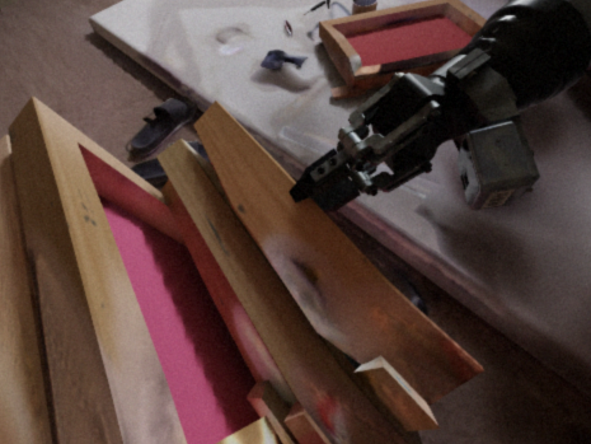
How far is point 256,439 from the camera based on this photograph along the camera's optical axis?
15.9cm

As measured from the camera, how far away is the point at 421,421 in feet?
0.420

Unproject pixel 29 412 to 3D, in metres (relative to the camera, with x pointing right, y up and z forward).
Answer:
(-0.130, -0.093, 0.113)

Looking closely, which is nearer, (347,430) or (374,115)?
(347,430)

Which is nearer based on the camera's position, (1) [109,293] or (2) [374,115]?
(1) [109,293]

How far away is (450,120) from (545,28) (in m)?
0.060

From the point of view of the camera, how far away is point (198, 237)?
284mm

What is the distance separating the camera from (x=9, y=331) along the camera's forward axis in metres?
0.134

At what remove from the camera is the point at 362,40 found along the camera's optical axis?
96.7 centimetres

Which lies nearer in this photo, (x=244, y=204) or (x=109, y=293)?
(x=109, y=293)

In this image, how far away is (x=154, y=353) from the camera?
0.417ft

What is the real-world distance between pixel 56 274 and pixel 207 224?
0.130m

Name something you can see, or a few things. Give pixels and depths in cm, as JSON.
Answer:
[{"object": "dark blue-purple cloth", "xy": [280, 56], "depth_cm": 96.5}, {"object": "black slipper", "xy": [156, 132], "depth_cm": 88.4}]

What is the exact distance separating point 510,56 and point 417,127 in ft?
0.203

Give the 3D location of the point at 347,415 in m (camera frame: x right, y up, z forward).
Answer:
(0.030, -0.120, 0.171)

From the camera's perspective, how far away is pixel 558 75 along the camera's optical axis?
18.9 cm

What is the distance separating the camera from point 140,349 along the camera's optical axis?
0.120 metres

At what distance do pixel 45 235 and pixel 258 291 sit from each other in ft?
0.473
